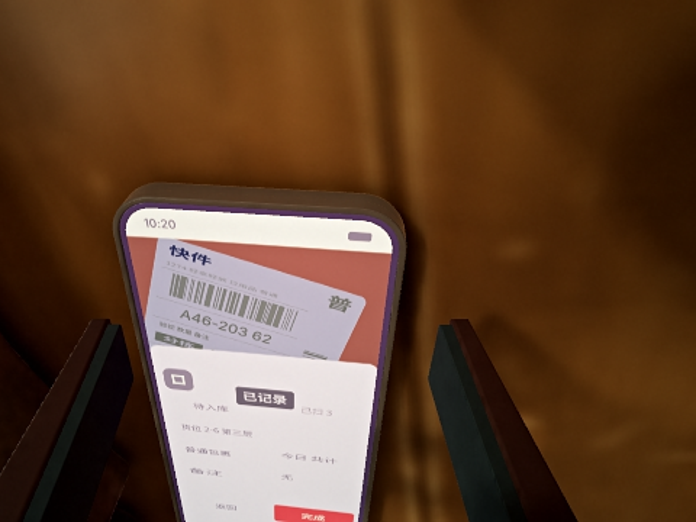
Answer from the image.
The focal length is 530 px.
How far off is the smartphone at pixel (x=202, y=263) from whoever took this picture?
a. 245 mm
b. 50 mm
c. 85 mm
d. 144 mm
d
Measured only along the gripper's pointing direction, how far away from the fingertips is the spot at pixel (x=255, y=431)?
7 mm
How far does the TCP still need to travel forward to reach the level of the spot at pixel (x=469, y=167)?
11 mm
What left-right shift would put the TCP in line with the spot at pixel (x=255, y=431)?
9 mm to the left
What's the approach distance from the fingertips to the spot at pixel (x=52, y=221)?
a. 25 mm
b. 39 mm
a
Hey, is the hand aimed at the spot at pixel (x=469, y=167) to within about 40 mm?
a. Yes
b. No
b
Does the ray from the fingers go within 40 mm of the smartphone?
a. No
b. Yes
b
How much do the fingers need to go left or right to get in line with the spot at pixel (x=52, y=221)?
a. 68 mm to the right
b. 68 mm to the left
b
